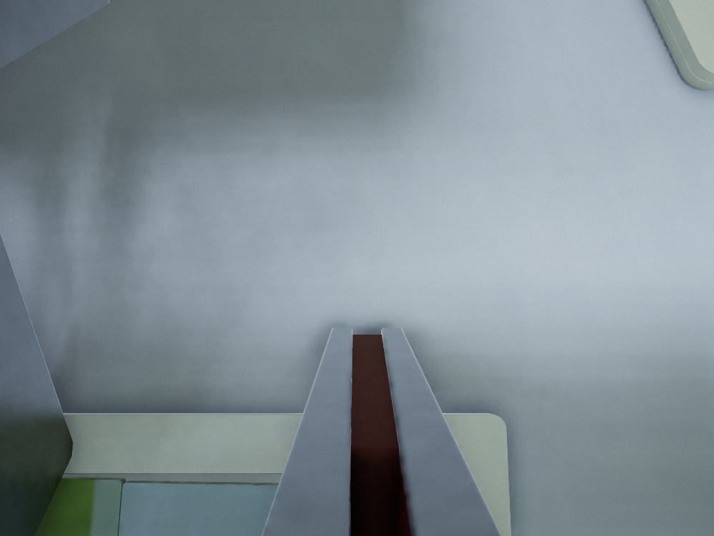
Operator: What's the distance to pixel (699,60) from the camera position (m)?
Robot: 0.115 metres
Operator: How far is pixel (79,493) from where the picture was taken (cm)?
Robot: 10.2 centimetres
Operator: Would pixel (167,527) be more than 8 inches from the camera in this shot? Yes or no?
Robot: No
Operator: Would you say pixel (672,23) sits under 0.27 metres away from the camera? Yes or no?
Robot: Yes
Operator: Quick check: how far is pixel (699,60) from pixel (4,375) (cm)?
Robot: 13.0 centimetres
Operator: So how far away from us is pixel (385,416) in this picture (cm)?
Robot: 6.7 centimetres
